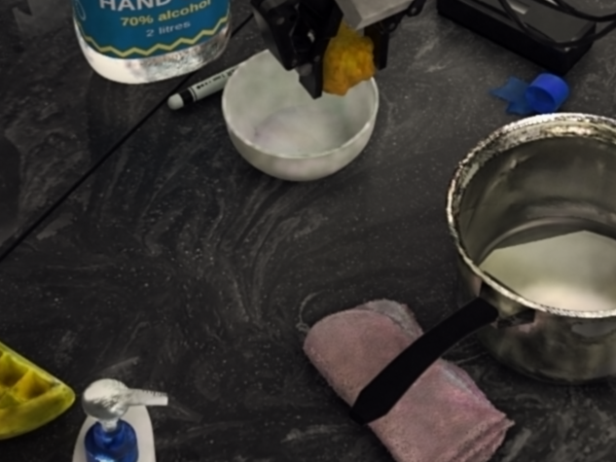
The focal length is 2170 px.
(1) i need the depth for the metal pot @ (x=593, y=292)
In m, please.
Solution: Roughly 1.53 m
(2) how far apart the metal pot @ (x=593, y=292) and the spot at (x=455, y=403)
In m, please.
Solution: Roughly 0.16 m
(3) From this vantage point, how far off is the spot at (x=130, y=312) in m?
Solution: Roughly 1.53 m
